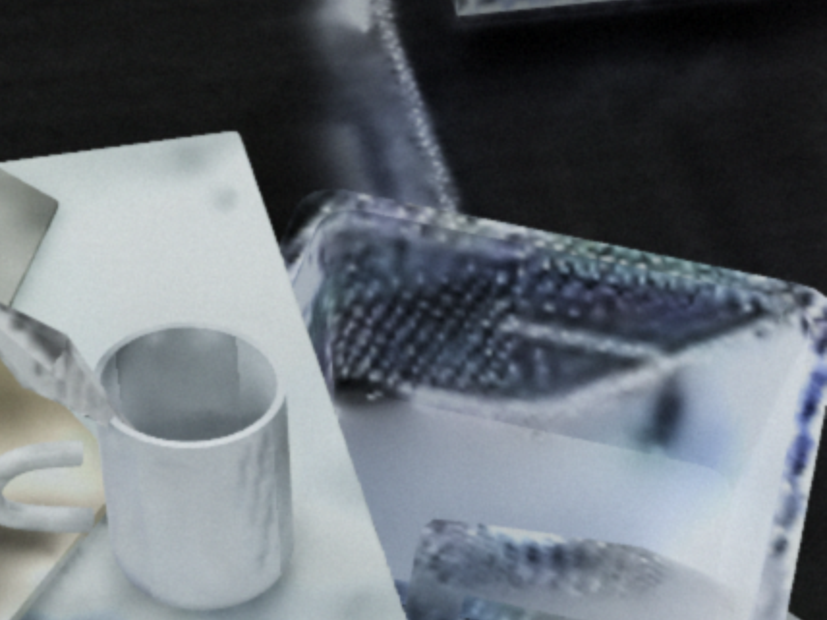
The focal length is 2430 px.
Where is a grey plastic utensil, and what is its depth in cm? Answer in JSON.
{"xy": [22, 338], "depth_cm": 81.9}
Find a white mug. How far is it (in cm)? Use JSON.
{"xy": [186, 468], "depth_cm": 84.1}
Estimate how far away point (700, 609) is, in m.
1.477
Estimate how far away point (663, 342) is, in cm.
163.8
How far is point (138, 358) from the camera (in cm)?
88.3
